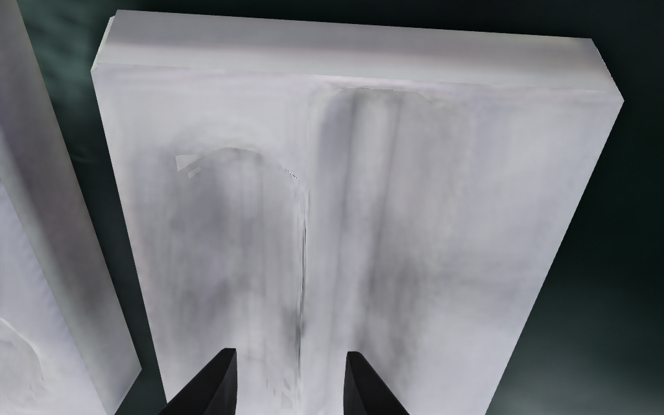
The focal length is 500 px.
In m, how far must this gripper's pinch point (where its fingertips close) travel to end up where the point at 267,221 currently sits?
0.036

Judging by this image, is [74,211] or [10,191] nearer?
[10,191]

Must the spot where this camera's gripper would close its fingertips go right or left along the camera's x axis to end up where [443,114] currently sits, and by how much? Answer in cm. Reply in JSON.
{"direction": "right", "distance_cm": 3.1}

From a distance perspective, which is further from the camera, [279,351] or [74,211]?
[279,351]

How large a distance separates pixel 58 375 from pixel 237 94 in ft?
0.321

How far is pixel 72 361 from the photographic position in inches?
5.13

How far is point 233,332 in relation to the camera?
14.6 cm

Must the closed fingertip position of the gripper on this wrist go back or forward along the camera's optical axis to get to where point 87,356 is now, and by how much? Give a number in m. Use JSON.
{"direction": "forward", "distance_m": 0.018}

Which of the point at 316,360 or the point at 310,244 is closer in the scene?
the point at 310,244

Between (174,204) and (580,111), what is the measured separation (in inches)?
3.15

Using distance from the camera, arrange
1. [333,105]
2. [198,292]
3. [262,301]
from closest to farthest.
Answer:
[333,105]
[198,292]
[262,301]

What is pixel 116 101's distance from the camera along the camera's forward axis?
87 millimetres

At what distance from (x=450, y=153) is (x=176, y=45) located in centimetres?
5.5

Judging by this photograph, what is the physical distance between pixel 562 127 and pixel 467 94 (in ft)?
0.064

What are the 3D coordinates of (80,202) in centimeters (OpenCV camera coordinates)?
(-6.3, -0.1, 12.4)

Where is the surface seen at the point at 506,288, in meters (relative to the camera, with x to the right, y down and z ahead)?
(0.041, 0.019, 0.117)

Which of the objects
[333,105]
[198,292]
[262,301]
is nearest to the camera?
[333,105]

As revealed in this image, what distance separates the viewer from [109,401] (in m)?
0.148

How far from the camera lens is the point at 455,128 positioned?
9.4cm

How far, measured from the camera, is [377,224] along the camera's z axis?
129mm

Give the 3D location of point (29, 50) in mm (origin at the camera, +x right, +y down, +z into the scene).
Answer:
(-62, -32, 102)

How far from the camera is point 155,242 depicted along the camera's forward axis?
107mm

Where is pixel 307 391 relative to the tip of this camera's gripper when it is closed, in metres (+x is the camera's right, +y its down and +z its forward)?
(0.002, 0.019, 0.037)

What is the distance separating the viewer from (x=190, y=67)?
0.279 ft

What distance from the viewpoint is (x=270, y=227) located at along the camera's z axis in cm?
12.1

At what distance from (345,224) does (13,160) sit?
0.245ft

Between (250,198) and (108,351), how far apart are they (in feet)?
0.221
